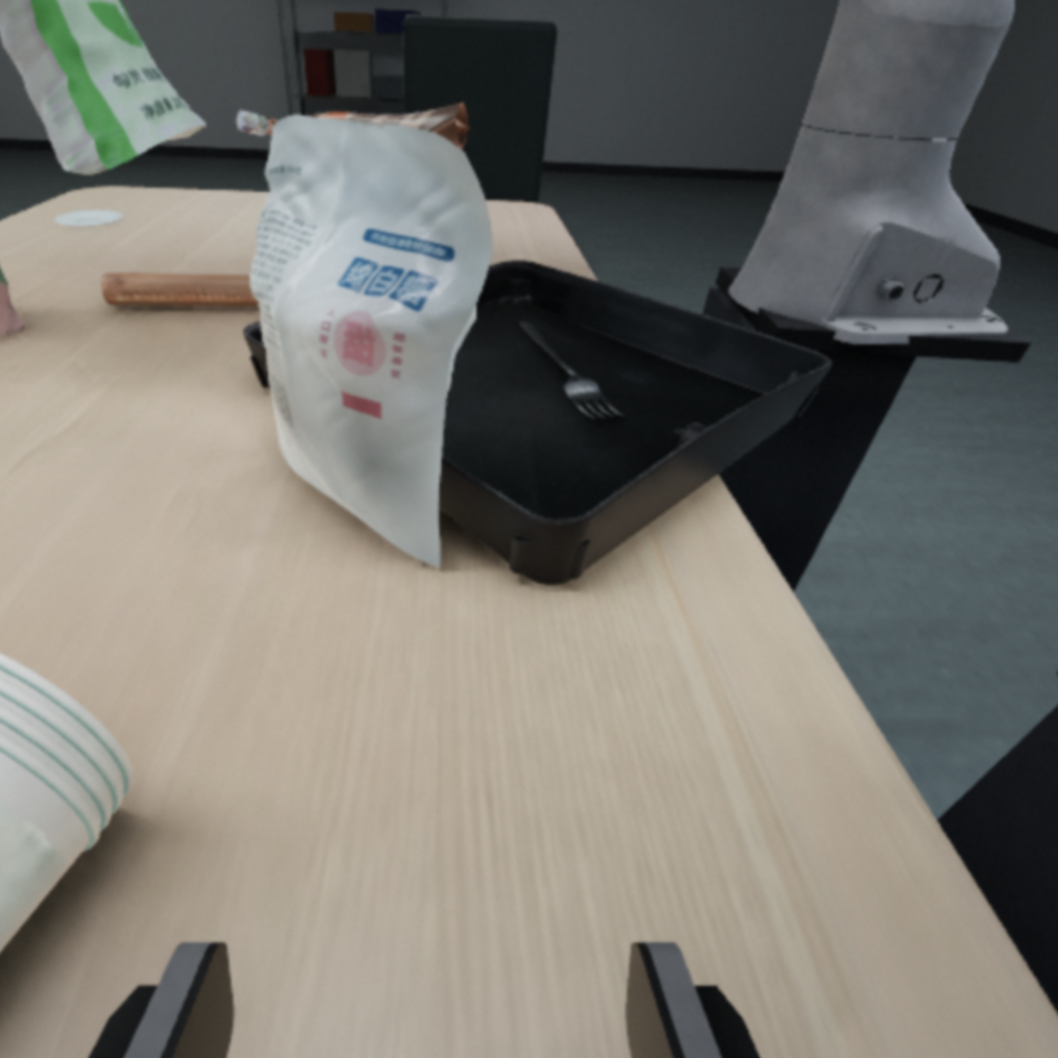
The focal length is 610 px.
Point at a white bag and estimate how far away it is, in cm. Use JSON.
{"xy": [341, 260], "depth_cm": 24.4}
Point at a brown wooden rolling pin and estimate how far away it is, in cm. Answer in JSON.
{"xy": [116, 295], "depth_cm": 51.1}
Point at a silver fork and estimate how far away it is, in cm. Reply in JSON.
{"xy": [590, 392], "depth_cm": 41.3}
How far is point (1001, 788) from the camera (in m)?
0.260
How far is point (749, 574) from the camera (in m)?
0.286
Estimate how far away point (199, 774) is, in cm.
20.0
